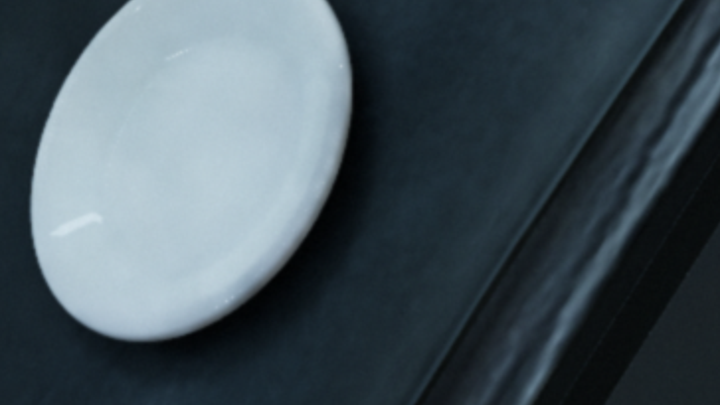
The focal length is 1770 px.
Input: The white round dish @ (175,147) vs the spot at (608,60): is the first one farther from the camera? (Y/N)
Output: Y.
Input: The spot at (661,162) vs the spot at (222,64): is the first one farther from the camera? (Y/N)
Output: N.
Input: The spot at (70,139) vs the spot at (643,166): is the first one farther from the camera? (Y/N)
Output: Y.
Input: In this picture, how far from the camera is the spot at (177,303) in centimeters? A rough figure will do.
Output: 42 cm.
